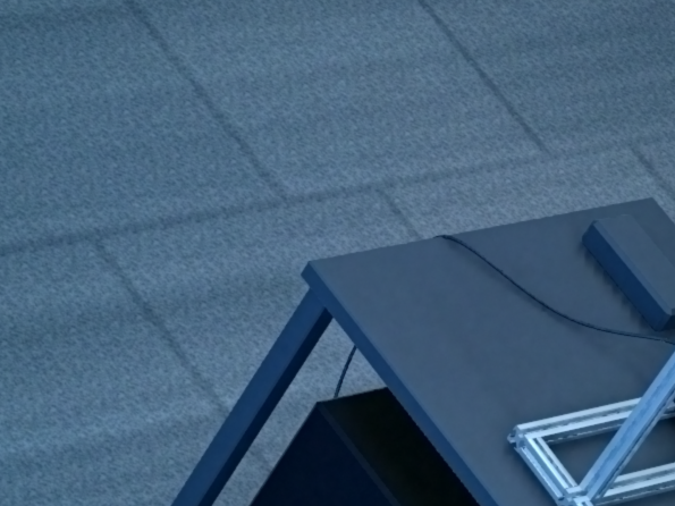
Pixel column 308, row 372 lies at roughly 5.31 m from the camera.
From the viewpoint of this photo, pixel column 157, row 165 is 5.47 m away.
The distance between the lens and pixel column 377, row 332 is 4.34 m.
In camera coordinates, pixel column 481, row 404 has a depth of 4.33 m.
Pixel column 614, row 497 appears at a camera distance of 4.29 m.
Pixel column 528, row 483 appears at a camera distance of 4.27 m.
